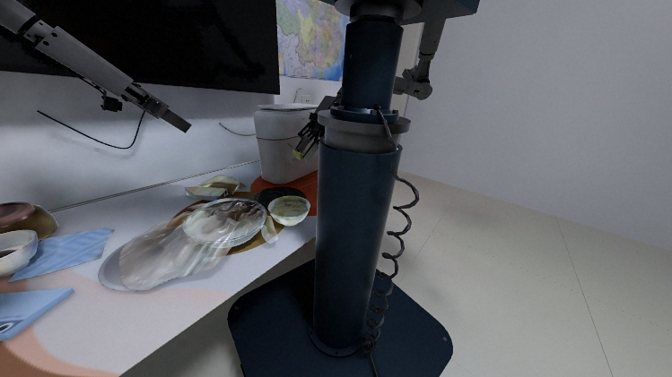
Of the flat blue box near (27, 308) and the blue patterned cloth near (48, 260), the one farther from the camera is the blue patterned cloth.
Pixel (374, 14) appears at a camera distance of twenty-eight centimetres.
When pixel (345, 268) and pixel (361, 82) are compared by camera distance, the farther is pixel (345, 268).
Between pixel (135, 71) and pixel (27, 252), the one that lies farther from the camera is pixel (135, 71).
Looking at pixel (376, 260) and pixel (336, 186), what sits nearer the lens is pixel (336, 186).
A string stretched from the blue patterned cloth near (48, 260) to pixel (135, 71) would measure fifty centimetres.
